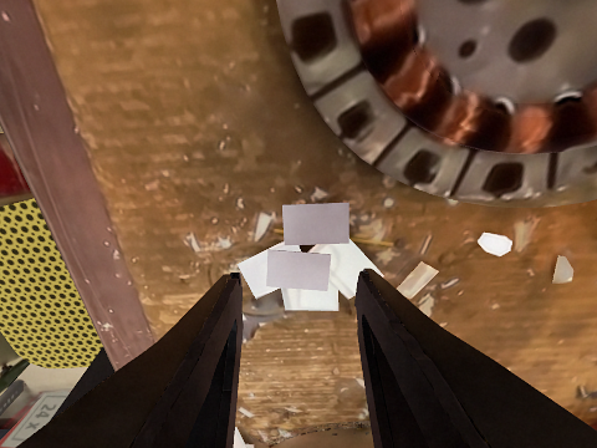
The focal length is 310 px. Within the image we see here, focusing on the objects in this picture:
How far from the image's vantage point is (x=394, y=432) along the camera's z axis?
75 mm

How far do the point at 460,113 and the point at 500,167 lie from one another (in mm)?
25

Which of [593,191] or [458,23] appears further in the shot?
[593,191]

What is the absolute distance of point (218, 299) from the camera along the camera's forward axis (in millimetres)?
79

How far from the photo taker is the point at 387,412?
0.078m

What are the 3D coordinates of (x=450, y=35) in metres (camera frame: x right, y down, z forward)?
(0.037, -0.046, 0.076)

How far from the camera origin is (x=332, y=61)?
8.2 centimetres

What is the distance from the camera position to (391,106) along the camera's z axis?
0.289 ft

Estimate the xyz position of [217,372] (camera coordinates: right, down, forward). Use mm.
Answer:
(-22, 40, 83)

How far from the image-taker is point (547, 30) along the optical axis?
2.88 inches

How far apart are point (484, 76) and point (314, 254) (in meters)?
0.077

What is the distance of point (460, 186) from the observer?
0.325 feet

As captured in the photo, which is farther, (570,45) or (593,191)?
(593,191)

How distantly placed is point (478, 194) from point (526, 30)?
45mm

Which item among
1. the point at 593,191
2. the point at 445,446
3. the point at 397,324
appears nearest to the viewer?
the point at 445,446

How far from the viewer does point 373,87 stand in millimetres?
85

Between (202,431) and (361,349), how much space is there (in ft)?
0.155
